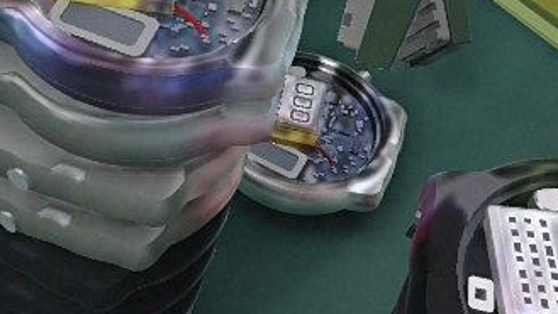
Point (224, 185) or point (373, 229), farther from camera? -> Point (373, 229).
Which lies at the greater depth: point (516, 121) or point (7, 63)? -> Point (516, 121).
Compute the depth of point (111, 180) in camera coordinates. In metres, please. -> 0.141 m.
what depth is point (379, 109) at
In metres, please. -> 0.237 m.
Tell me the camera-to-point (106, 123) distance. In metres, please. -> 0.135 m.
